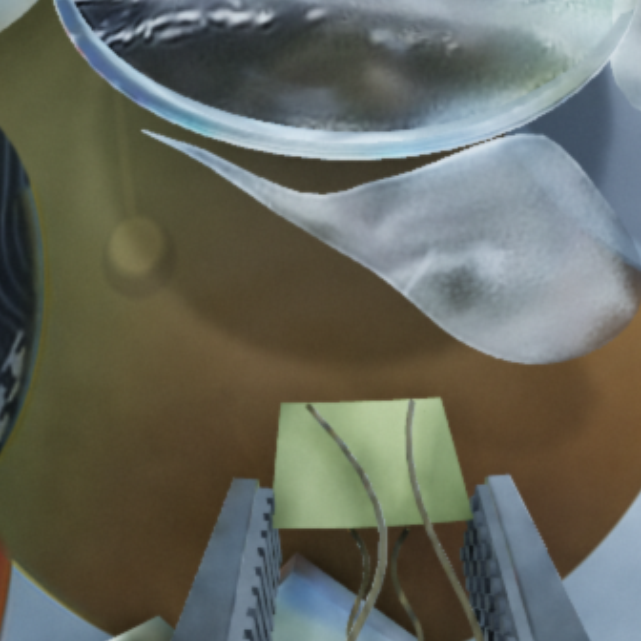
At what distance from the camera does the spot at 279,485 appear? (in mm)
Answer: 104 mm
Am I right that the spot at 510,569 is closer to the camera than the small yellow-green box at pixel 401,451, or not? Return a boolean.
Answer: True
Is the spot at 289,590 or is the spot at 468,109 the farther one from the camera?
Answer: The spot at 289,590
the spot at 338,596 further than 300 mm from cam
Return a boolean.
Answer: False
